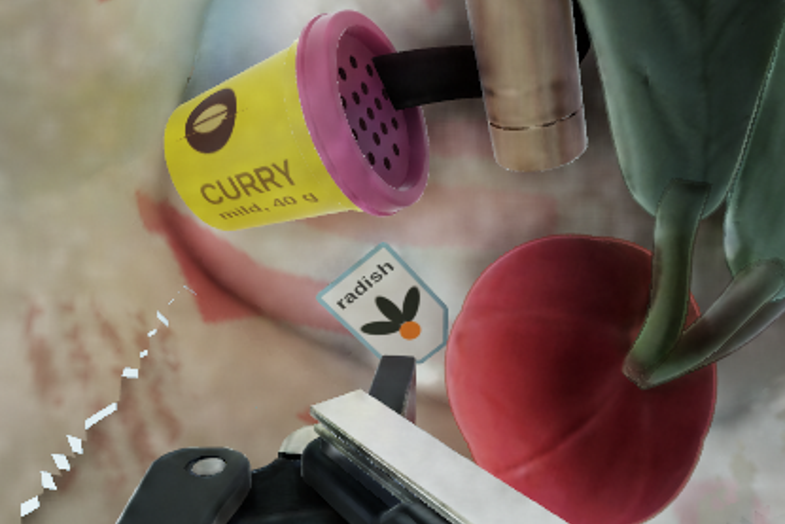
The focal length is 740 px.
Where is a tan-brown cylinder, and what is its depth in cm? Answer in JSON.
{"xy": [519, 25], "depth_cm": 17.2}
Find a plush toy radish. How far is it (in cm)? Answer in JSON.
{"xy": [615, 337], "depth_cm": 19.0}
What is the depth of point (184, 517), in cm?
9.3
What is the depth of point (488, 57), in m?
0.18
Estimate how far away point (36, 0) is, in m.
0.14
